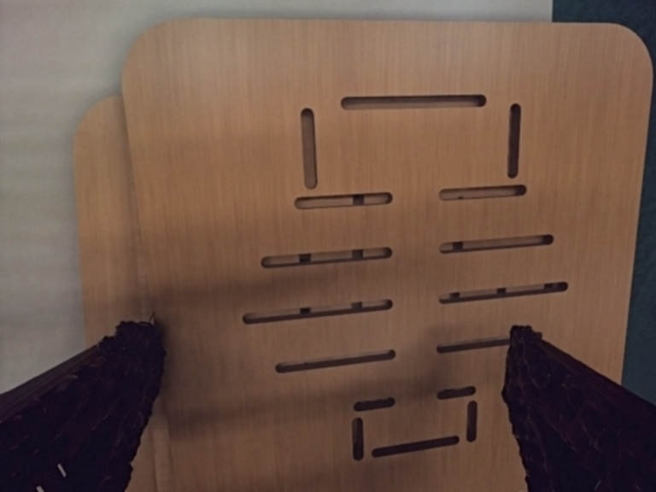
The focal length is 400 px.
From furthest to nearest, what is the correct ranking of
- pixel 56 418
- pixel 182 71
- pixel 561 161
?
pixel 561 161 → pixel 182 71 → pixel 56 418

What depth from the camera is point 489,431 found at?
126 mm

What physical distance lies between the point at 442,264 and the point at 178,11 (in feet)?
0.313

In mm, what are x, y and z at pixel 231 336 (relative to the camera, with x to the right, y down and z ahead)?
(-25, 24, 106)

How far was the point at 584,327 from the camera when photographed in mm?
125

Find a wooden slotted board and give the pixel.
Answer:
(225, 91)

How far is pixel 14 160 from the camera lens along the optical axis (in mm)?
102

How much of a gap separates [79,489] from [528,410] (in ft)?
0.305

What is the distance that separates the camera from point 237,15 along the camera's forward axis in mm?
104

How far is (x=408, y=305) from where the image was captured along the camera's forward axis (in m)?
0.113

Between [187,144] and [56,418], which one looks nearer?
[56,418]

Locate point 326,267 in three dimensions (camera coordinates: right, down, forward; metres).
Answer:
(0.000, 0.006, 0.107)

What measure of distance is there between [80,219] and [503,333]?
121mm

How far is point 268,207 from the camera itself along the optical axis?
0.334ft

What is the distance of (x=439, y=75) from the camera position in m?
0.103

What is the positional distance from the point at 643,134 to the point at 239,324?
0.126 meters

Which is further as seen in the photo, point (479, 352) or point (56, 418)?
point (479, 352)

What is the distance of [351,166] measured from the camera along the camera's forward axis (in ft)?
0.340
